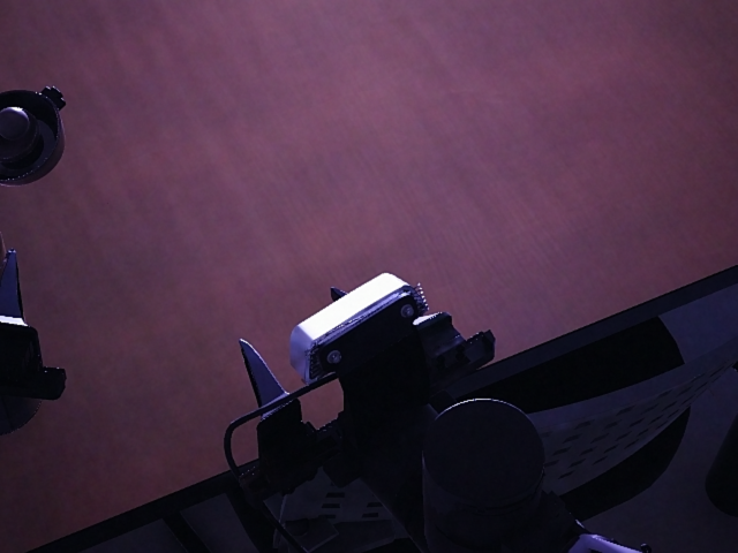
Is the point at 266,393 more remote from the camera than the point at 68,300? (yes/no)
No.
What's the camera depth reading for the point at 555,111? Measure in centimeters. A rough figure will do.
119 centimeters.
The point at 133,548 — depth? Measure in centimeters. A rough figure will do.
176 centimeters.
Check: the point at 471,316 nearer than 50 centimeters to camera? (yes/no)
No.
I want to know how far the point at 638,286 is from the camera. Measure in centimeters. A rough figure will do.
109 centimeters.
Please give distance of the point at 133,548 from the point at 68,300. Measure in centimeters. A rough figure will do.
76 centimeters.
